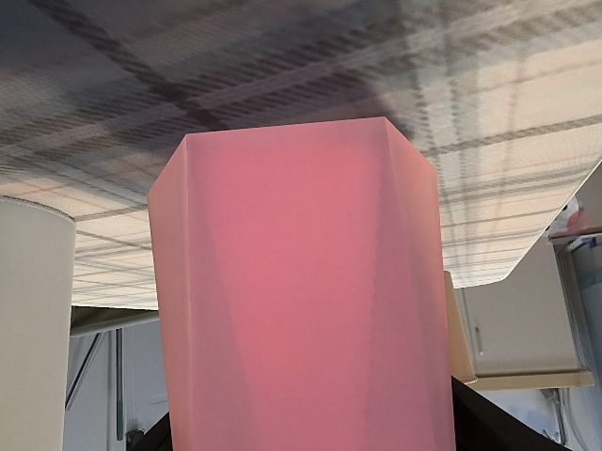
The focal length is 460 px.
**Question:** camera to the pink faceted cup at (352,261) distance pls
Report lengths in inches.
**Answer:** 3.1 in

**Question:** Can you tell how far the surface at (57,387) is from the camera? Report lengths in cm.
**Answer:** 14.6 cm

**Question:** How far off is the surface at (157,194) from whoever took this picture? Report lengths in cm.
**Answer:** 10.4 cm

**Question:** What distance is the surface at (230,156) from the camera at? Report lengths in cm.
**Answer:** 8.3 cm

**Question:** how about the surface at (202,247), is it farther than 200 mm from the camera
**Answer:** no

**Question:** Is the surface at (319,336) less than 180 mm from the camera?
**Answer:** yes

